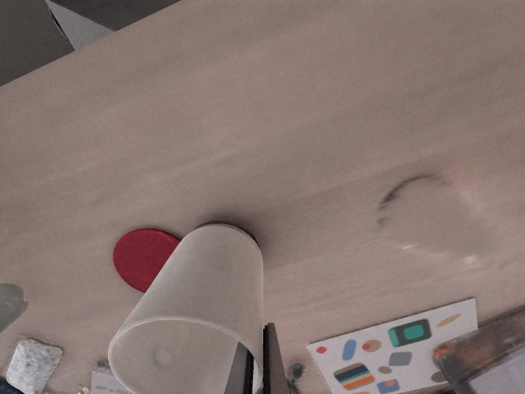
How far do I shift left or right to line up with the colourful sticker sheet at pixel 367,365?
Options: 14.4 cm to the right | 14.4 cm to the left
14.4 cm to the right
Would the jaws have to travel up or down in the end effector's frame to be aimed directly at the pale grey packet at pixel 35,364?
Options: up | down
down
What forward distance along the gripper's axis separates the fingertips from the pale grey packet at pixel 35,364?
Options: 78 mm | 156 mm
156 mm
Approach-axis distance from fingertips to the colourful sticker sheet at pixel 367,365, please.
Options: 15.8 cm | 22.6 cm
15.8 cm
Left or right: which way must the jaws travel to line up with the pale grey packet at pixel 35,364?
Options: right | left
left
